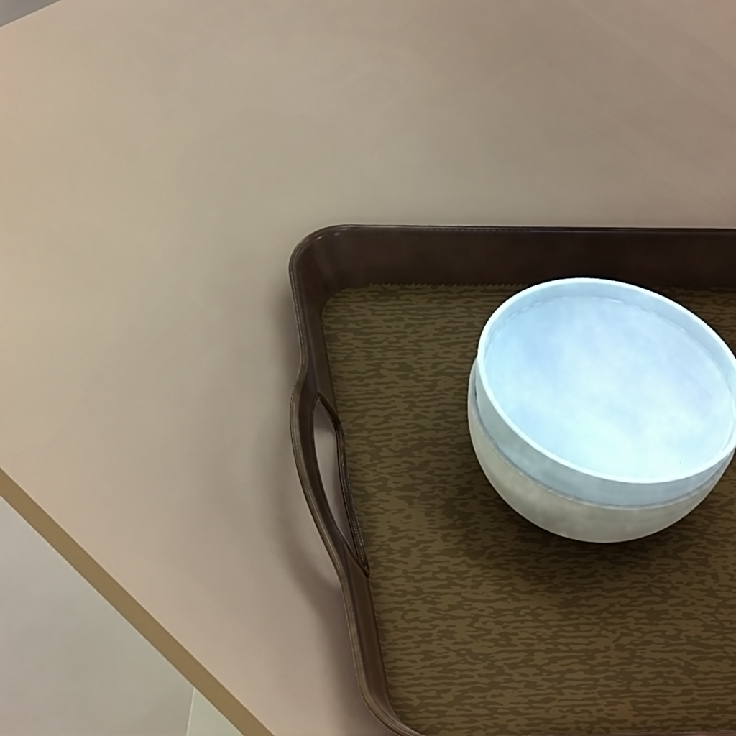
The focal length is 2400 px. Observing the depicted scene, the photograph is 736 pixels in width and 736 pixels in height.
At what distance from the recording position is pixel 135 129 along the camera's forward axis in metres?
1.159

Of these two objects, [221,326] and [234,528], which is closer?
[234,528]

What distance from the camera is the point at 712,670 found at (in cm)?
98.0

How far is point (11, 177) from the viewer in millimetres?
1122

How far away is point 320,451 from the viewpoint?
3.392 feet

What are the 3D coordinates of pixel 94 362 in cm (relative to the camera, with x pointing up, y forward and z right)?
(0.2, 105.0, -12.0)

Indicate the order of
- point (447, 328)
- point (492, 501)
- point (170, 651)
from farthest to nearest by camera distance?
1. point (447, 328)
2. point (492, 501)
3. point (170, 651)

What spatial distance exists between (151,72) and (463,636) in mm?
366

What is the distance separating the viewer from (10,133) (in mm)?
1144

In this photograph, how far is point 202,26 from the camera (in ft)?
4.002

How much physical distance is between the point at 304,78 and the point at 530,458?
322 mm

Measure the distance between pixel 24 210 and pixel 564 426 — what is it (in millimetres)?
274

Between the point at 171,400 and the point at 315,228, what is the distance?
0.438 feet

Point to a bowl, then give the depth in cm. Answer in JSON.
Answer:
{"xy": [577, 411], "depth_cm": 103.5}

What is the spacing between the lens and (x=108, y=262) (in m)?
1.094

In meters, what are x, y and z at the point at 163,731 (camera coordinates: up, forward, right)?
(-0.304, 2.003, -0.171)

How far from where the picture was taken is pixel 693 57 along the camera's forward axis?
4.139ft

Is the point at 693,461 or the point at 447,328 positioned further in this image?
the point at 447,328
